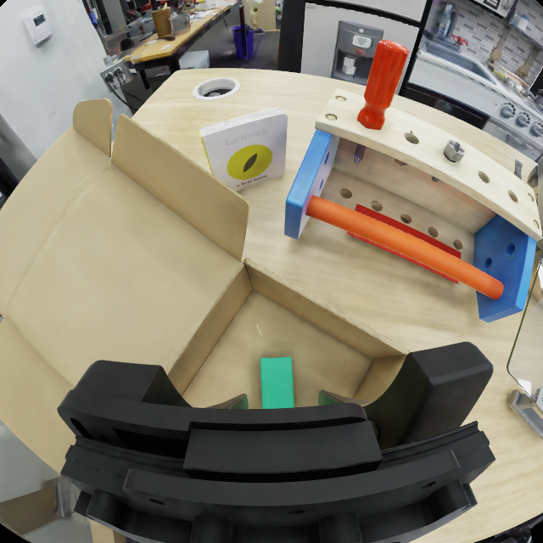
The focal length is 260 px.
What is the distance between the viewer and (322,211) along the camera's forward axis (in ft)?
0.721

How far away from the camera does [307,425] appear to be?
36 millimetres

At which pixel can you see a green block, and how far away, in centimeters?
[280,377], 21.7 centimeters

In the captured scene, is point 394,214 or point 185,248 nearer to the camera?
point 185,248

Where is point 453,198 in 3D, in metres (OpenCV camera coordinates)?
(0.217, -0.088, 0.251)

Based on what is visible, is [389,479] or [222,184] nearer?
[389,479]

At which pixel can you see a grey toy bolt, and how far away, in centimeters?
[456, 148], 17.6 centimeters

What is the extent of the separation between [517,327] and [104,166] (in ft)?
1.662

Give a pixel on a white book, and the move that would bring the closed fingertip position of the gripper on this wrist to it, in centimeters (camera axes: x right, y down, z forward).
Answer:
(260, 144), offset (-1.8, -21.1, 10.4)

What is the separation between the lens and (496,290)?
18.9 cm

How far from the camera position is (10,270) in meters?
0.141

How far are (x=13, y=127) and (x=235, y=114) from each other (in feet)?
2.214

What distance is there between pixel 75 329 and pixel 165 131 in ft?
1.130

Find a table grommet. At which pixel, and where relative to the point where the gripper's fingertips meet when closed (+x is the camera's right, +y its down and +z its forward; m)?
[196, 92], offset (-0.150, -0.419, 0.253)

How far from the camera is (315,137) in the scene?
19.8 centimetres

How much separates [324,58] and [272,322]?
2.206 feet

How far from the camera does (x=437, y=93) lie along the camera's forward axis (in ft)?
1.689

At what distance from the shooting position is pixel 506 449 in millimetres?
181

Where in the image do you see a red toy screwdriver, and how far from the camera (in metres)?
(378,91), 0.152 metres

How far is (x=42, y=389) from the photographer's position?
0.127 meters

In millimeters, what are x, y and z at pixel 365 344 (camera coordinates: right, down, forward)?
(80, 62, 208)

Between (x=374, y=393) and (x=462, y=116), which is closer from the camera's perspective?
(x=374, y=393)
